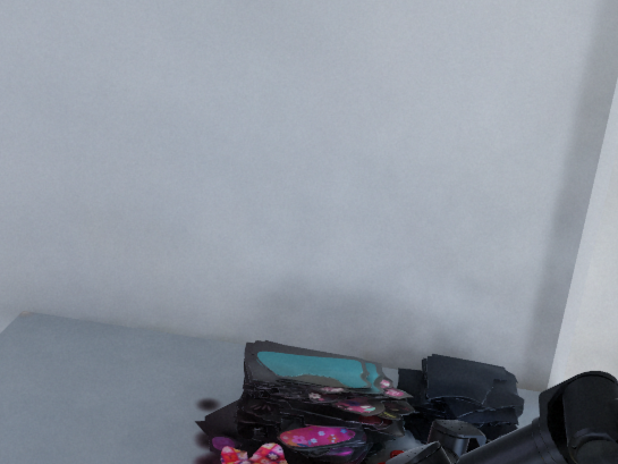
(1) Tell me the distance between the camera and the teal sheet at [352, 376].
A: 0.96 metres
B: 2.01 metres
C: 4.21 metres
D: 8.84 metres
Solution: B
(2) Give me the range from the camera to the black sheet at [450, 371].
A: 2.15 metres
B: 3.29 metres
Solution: A
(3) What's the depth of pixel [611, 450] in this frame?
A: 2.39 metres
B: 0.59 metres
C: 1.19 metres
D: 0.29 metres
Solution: C
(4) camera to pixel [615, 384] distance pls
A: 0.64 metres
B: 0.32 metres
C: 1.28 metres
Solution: C
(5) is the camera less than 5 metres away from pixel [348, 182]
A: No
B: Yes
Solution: B
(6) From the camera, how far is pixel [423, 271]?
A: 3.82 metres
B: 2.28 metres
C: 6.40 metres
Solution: B
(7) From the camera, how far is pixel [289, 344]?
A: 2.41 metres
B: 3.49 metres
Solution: A
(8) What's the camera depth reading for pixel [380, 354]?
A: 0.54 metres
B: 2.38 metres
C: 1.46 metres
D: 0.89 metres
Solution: B
